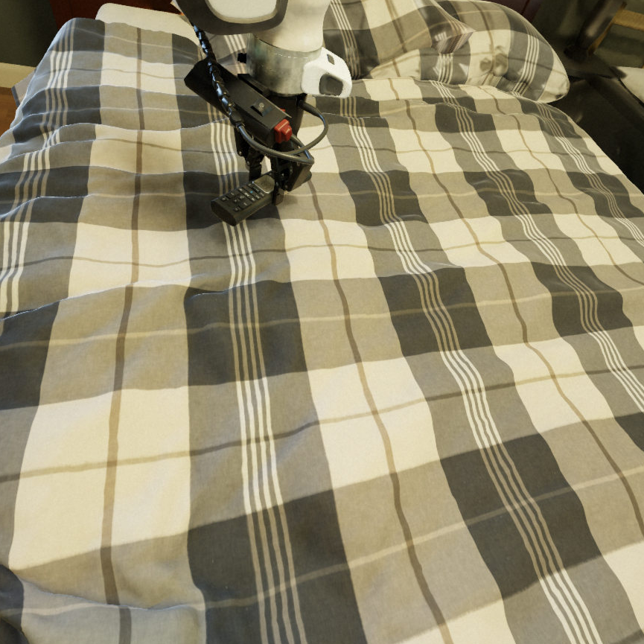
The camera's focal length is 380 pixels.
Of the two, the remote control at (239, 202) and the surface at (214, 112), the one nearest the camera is the remote control at (239, 202).
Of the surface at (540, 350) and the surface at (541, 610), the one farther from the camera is the surface at (540, 350).
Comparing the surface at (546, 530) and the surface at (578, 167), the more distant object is the surface at (578, 167).
